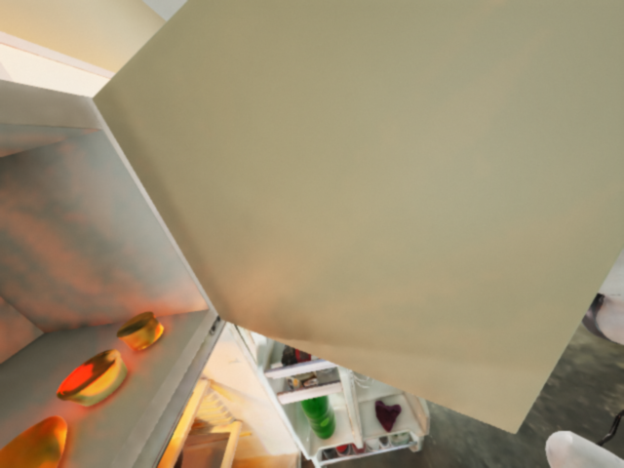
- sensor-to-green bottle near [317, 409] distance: 64.5 centimetres
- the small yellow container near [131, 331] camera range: 41.0 centimetres
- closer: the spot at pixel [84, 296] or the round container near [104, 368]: the round container near [104, 368]
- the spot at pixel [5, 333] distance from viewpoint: 49.3 centimetres
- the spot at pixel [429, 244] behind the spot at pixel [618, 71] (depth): 7.8 centimetres
